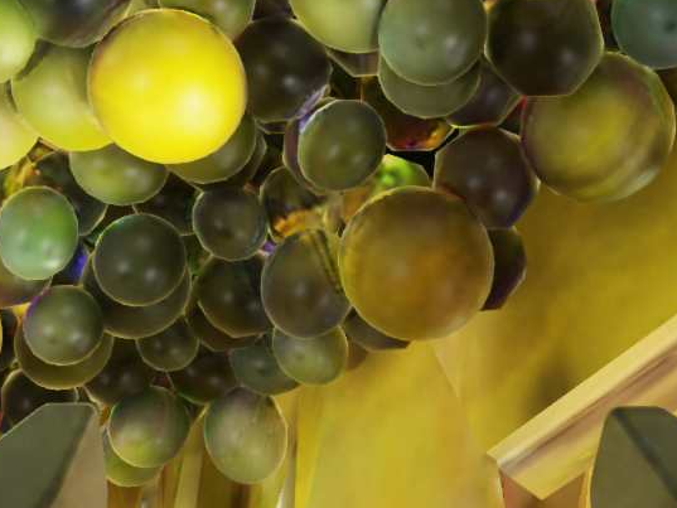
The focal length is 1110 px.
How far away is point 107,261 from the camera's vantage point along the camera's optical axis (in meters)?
0.217

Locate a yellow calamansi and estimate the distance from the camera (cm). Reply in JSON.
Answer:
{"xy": [172, 112], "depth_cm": 18.1}

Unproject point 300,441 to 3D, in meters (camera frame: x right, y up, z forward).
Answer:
(-0.009, -0.044, 0.261)

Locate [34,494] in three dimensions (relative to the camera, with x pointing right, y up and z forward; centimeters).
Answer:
(-1.9, -1.5, 6.9)

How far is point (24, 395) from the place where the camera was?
0.266 metres

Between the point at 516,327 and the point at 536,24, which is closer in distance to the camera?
the point at 536,24

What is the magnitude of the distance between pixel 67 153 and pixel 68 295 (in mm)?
30

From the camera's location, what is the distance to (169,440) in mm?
265

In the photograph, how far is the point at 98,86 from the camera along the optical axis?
0.183m

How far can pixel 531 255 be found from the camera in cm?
23.2

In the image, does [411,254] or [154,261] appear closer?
[411,254]

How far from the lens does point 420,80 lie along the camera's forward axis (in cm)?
18.1

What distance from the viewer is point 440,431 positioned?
0.716ft

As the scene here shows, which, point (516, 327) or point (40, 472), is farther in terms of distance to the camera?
point (516, 327)

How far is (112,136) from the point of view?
188 millimetres

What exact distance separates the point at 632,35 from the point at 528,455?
0.252 ft

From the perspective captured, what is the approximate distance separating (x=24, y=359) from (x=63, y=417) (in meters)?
0.174

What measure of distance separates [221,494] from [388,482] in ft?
0.302
